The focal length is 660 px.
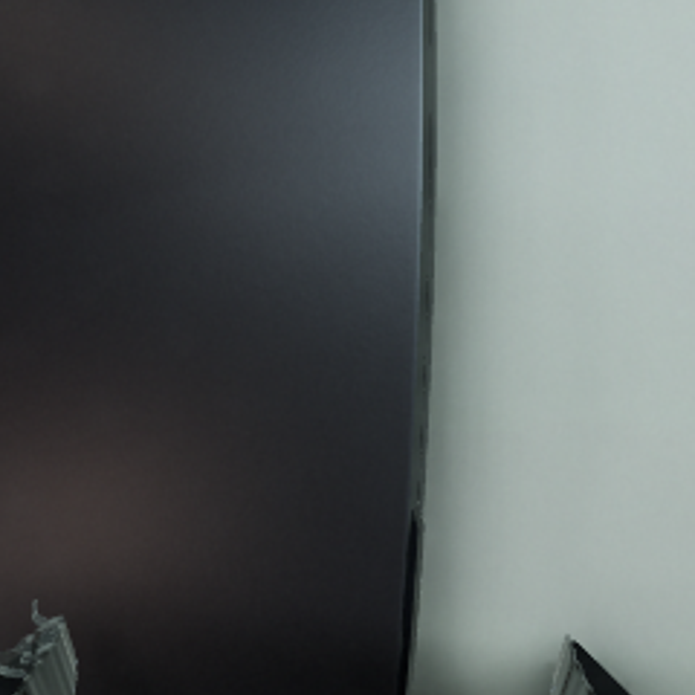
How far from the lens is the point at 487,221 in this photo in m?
0.118

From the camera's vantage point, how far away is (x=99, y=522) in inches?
4.72

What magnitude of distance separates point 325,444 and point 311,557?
0.72 inches

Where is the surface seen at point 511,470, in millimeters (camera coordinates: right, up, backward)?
(29, -21, -112)

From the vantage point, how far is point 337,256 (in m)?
0.103

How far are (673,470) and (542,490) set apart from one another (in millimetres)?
23

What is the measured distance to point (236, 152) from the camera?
113mm

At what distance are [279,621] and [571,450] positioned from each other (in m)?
0.058

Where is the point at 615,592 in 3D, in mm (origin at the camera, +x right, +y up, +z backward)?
(47, -41, -102)

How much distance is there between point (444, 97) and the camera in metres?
0.124

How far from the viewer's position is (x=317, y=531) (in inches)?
3.94

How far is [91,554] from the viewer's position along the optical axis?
0.120 m

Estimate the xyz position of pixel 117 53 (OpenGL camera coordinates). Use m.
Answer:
(-0.049, 0.066, -0.129)

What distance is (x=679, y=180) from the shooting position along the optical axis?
10.4cm

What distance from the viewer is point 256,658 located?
0.103m
